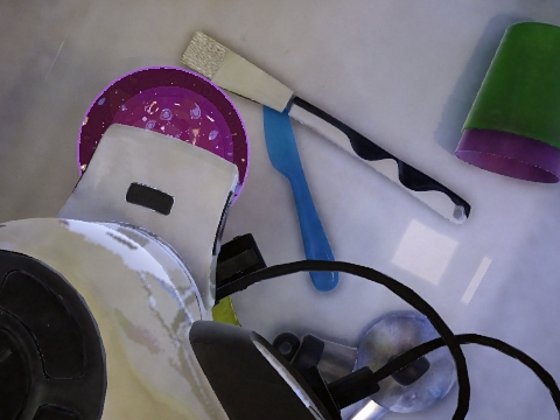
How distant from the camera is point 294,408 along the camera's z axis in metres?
0.249

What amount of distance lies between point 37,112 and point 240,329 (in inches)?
14.91

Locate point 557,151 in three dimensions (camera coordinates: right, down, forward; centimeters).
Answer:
(19.0, -4.0, 54.3)

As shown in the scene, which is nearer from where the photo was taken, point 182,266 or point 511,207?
point 182,266

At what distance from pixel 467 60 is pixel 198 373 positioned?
0.431 m

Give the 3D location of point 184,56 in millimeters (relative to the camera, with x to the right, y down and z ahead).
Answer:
(-71, -114, 586)

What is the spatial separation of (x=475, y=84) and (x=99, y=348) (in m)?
0.469

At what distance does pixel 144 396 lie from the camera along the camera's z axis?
0.208 meters

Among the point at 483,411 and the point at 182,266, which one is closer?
the point at 182,266

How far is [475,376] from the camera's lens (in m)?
0.609

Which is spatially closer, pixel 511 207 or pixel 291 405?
pixel 291 405

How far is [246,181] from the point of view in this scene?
0.608m

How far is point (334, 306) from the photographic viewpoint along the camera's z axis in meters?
0.621

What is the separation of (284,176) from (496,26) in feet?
0.649

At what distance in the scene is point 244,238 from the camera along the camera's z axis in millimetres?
448

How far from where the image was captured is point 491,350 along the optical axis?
60.5 cm

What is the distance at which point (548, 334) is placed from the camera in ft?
1.805
